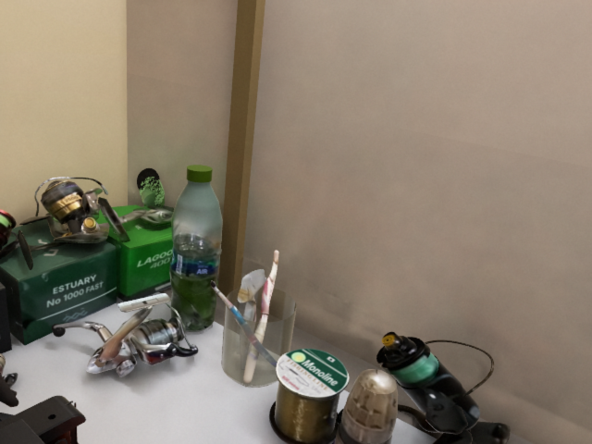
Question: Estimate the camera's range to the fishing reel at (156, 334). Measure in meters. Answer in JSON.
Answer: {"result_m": 0.557}

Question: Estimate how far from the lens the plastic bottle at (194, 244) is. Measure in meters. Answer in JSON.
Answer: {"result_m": 0.576}

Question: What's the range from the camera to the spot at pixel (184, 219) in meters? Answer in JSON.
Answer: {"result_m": 0.568}

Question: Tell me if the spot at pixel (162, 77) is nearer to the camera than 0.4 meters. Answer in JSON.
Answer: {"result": false}

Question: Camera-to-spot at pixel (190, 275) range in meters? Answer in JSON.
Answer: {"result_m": 0.590}

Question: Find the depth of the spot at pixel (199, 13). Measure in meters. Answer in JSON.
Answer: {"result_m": 0.644}

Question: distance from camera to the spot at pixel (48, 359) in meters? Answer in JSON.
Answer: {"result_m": 0.543}

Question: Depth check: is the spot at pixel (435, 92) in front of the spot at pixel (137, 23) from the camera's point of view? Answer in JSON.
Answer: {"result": true}

